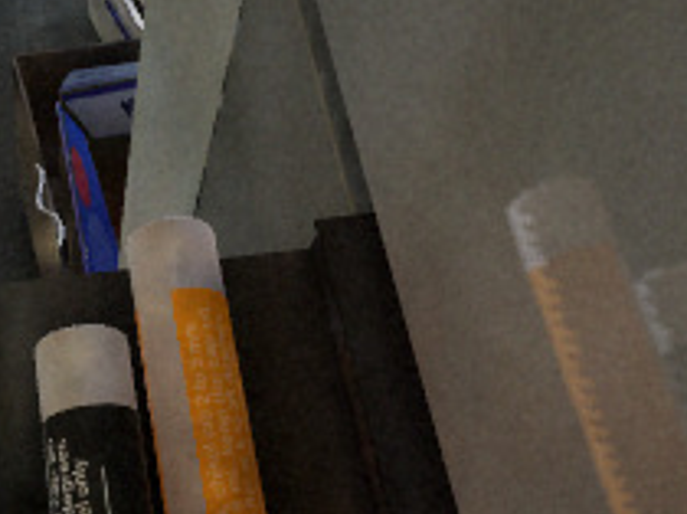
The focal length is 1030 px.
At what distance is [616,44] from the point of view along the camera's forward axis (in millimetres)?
125

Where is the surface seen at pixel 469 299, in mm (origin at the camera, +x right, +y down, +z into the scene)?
(19, 7, 165)

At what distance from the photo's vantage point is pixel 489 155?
0.510 feet

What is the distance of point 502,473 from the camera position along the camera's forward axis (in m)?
0.160

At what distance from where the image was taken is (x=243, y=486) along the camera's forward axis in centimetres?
16.7

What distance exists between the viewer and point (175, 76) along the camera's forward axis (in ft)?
1.237

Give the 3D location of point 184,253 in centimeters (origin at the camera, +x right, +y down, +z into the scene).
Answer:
(-2.8, -0.1, 18.3)

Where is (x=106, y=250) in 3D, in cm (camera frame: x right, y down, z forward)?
(-21.5, -0.7, 91.8)

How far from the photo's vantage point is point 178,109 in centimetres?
37.8

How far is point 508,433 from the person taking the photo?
157 millimetres

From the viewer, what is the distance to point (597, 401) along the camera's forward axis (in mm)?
134

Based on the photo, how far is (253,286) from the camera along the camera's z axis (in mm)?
203
